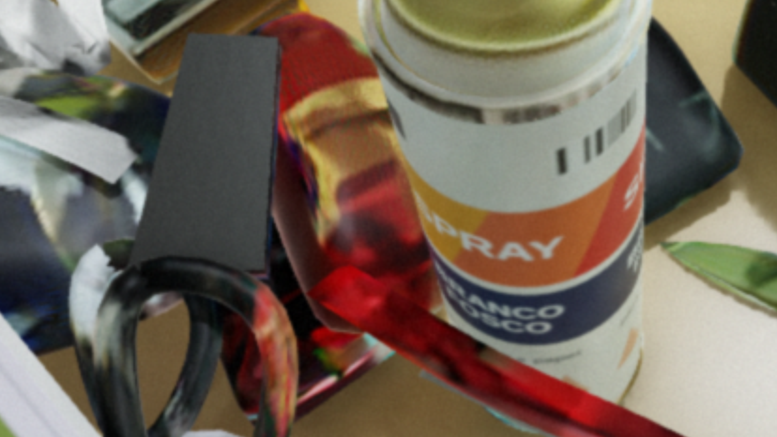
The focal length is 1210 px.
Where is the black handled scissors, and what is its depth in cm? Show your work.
Location: (213, 102)
Opposite edges: (69, 299), (269, 288)
Size in pixels = sqrt((269 - 69)^2 + (299 - 288)^2) = 200 px
Physical size ≈ 6.0 cm
Distance from the camera = focal length * physical size / size in pixels = 1210 * 6.0 / 200 = 36.3 cm
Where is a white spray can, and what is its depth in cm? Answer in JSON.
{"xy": [513, 92], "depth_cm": 23.3}
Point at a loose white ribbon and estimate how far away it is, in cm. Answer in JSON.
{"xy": [40, 27], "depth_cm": 42.3}
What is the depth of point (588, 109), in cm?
23.9
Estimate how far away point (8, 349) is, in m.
0.302
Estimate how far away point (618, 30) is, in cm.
24.0
